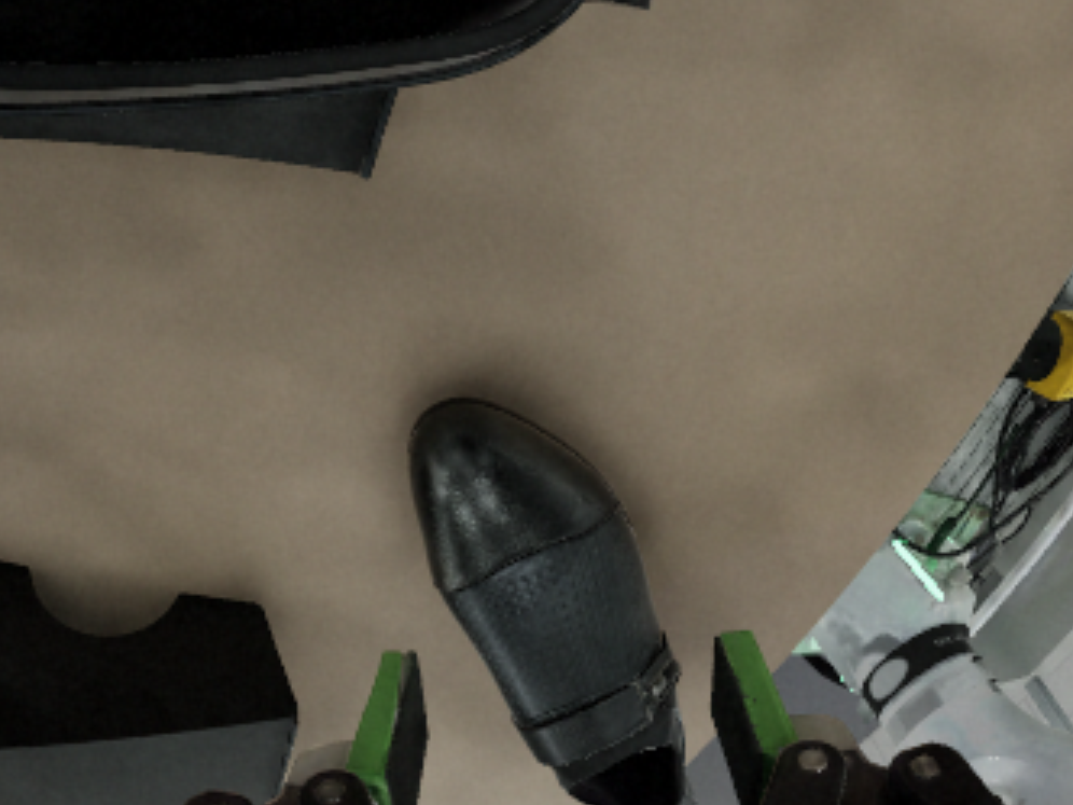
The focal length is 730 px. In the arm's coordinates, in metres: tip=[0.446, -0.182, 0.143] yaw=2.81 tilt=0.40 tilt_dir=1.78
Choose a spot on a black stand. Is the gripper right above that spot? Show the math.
Black stand: at (50, 725)
Spot straight below the gripper: (459, 330)
Error right in the picture ≈ -0.200 m
Error up in the picture ≈ -0.088 m
Picture right, in the arm's axes = (cos(yaw), sin(yaw)) = (cos(2.81), sin(2.81)) = (-0.946, 0.326)
Picture up, in the arm's axes = (-sin(yaw), cos(yaw)) = (-0.326, -0.946)
Move = error right × picture right + error up × picture up = -0.200 × (-0.946, 0.326) + (-0.088) × (-0.326, -0.946) = (0.218, 0.018) m
Goal = tip + move = (0.446, -0.182) + (0.218, 0.018) = (0.664, -0.164) m
Distance to move = √(0.218² + 0.018²) = 0.219 m
Lined up (within 0.02 m)? 0.219 ≥ 0.02, so no
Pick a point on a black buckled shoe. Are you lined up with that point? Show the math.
Black buckled shoe: at (525, 593)
Spot straight below the gripper: (459, 330)
Error right in the picture ≈ 0.007 m
Error up in the picture ≈ -0.096 m
Picture right, in the arm's axes = (cos(yaw), sin(yaw)) = (cos(2.81), sin(2.81)) = (-0.946, 0.326)
Picture up, in the arm's axes = (-sin(yaw), cos(yaw)) = (-0.326, -0.946)
Move = error right × picture right + error up × picture up = 0.007 × (-0.946, 0.326) + (-0.096) × (-0.326, -0.946) = (0.025, 0.093) m
Goal = tip + move = (0.446, -0.182) + (0.025, 0.093) = (0.471, -0.089) m
Distance to move = √(0.025² + 0.093²) = 0.096 m
Lined up (within 0.02 m)? 0.096 ≥ 0.02, so no
